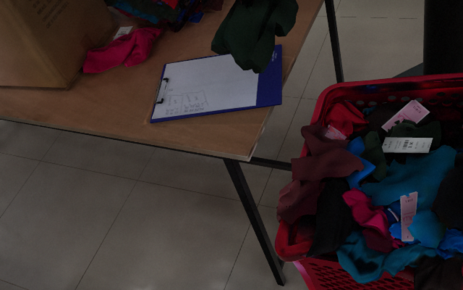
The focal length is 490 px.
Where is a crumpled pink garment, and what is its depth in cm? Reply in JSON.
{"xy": [128, 48], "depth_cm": 149.3}
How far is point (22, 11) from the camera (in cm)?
130.2
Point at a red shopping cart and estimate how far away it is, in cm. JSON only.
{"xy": [374, 93], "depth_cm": 109.7}
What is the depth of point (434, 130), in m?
1.021
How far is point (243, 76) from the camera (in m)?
1.314
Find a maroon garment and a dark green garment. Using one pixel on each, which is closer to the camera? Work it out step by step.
Maroon garment: pixel (346, 164), depth ≈ 94.2 cm
Dark green garment: pixel (251, 46), depth ≈ 108.8 cm
Comparison: 94.2 < 108.8
Closer: maroon garment
